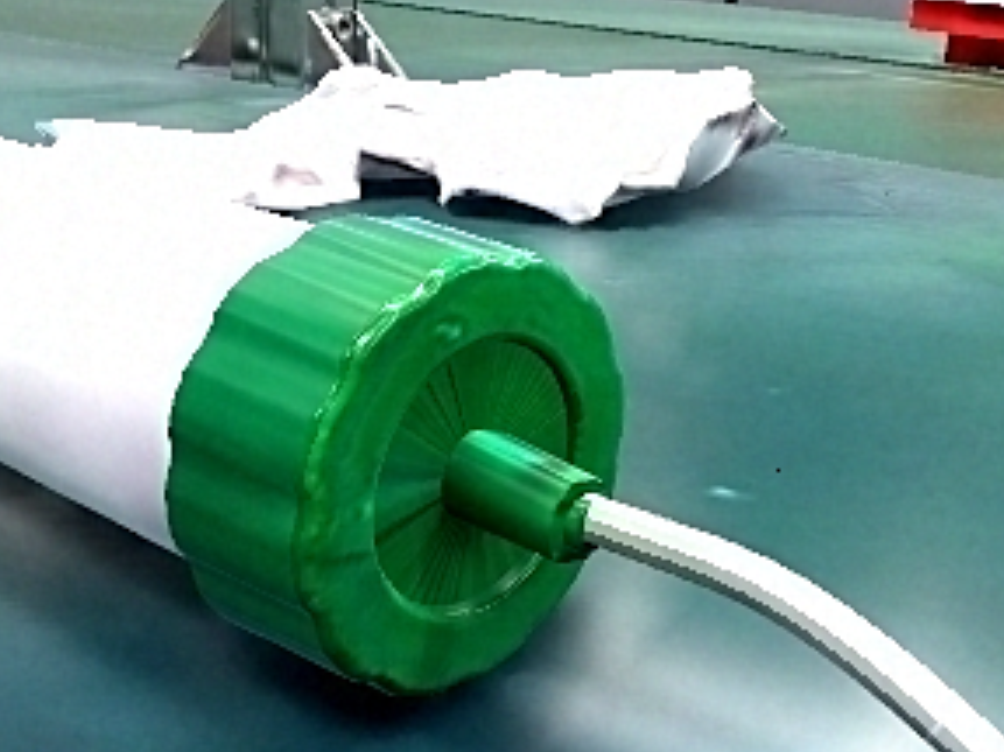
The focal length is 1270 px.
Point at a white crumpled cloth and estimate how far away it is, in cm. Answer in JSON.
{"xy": [641, 152], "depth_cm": 35.0}
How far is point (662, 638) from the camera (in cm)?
15.0
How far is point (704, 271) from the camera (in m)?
0.310
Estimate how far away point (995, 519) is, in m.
0.187
